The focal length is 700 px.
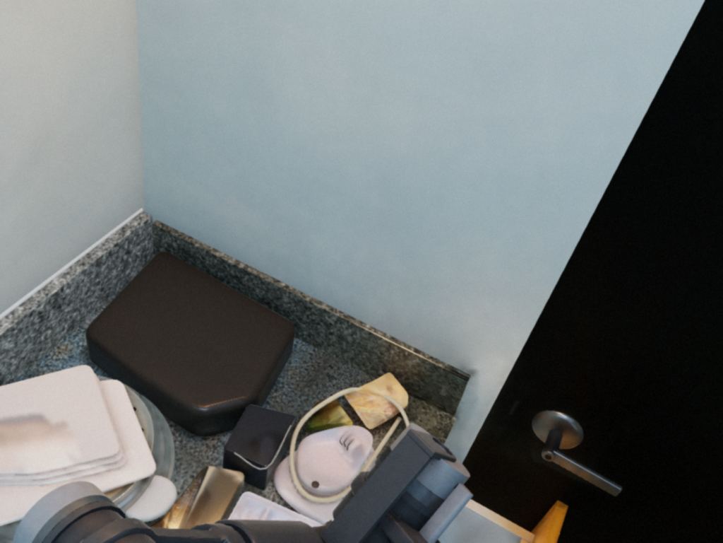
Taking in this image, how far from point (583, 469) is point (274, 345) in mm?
498

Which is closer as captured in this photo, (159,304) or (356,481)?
(356,481)

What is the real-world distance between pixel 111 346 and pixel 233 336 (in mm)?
181

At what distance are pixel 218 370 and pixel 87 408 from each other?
20.4 cm

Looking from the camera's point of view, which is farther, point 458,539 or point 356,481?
point 458,539

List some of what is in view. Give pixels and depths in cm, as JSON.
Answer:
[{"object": "black box", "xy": [267, 442], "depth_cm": 96.8}, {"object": "dark box", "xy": [175, 331], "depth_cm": 107.9}, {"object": "tan-yellow block", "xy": [370, 400], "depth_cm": 107.6}, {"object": "door handle", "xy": [551, 434], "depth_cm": 104.9}, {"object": "pale rounded-square slabs", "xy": [68, 410], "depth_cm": 88.4}]

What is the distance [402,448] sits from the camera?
616 mm

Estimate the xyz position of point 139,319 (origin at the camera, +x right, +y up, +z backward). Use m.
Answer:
(-0.346, -0.074, -1.083)

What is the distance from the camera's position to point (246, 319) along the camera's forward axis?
1.120m

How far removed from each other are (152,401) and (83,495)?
65.1cm

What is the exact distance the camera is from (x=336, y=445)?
3.324 feet

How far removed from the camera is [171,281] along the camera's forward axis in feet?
3.781

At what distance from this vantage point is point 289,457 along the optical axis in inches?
39.01

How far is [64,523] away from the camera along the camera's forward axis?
0.382 metres

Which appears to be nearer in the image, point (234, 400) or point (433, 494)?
point (433, 494)

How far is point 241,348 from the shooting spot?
42.37 inches

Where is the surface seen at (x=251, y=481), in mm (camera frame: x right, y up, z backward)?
(-155, -296, -979)

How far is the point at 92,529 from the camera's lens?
382mm
